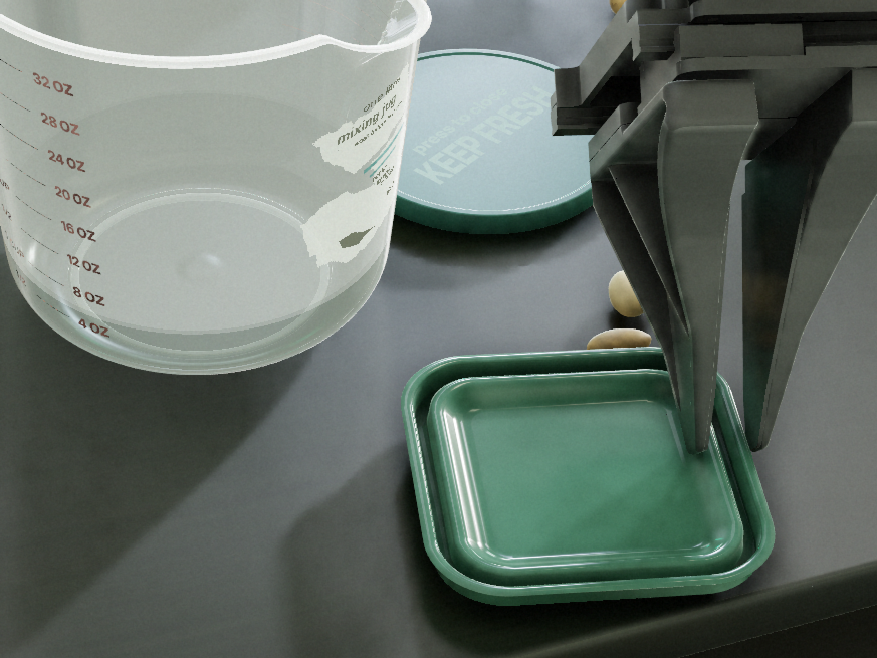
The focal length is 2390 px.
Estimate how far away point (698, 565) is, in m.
0.607
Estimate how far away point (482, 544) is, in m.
0.610
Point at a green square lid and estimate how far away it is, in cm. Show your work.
Location: (541, 482)
Edges: (413, 484), (754, 464)
Apparent size = √((754 - 413)² + (484 - 464)²) = 342 px
Real size ≈ 9.1 cm
Depth = focal length × real size / apparent size = 2390 × 9.1 / 342 = 63.6 cm
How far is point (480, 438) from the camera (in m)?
0.639
